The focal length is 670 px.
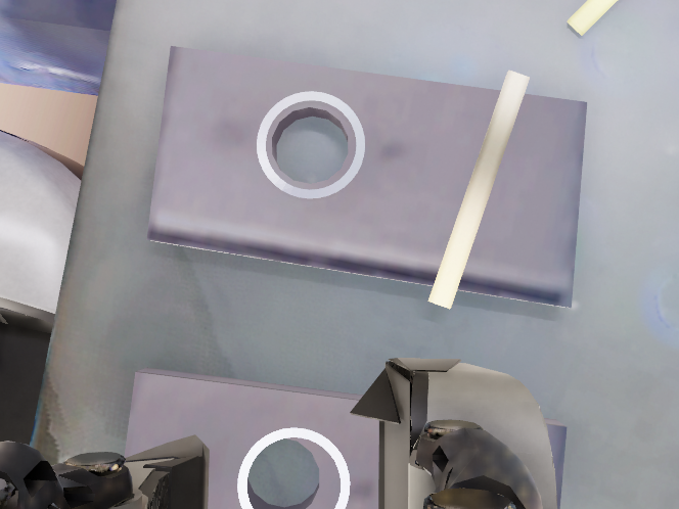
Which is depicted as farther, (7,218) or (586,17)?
(7,218)

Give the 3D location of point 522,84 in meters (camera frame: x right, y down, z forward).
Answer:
(0.044, -0.041, 0.161)

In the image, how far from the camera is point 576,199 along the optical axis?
0.161 meters

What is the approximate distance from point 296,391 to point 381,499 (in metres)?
0.046

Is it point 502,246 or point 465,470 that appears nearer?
point 465,470

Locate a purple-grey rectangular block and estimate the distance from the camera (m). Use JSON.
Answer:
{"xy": [199, 176], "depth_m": 0.165}

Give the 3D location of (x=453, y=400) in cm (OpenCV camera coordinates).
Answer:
(1.7, 2.2, 10.1)

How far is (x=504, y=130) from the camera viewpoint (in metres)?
0.161

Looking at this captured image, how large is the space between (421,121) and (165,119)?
0.063 m

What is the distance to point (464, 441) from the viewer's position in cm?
7.9

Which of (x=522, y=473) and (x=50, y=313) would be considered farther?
(x=50, y=313)

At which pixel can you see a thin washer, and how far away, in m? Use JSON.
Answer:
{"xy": [287, 187], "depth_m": 0.162}

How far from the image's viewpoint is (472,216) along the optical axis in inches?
6.31

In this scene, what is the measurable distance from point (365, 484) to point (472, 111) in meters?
0.093

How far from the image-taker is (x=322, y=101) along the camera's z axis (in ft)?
0.535

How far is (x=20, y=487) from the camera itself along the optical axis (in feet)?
0.211

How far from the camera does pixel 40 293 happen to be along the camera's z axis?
0.600m

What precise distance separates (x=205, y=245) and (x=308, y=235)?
0.025m

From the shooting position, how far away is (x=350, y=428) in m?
0.161
